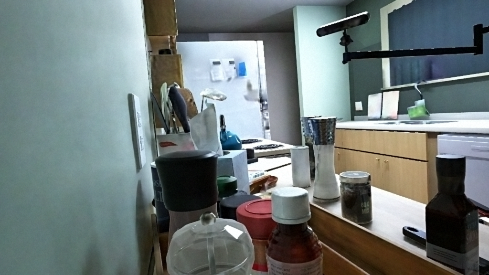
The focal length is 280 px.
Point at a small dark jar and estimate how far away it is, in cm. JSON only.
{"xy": [360, 214], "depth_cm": 50.0}
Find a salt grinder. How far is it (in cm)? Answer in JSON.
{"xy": [327, 186], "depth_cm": 62.8}
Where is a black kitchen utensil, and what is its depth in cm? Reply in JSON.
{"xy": [181, 114], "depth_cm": 71.6}
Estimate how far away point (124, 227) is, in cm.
29.3
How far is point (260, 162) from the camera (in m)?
1.17
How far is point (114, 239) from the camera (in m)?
0.25
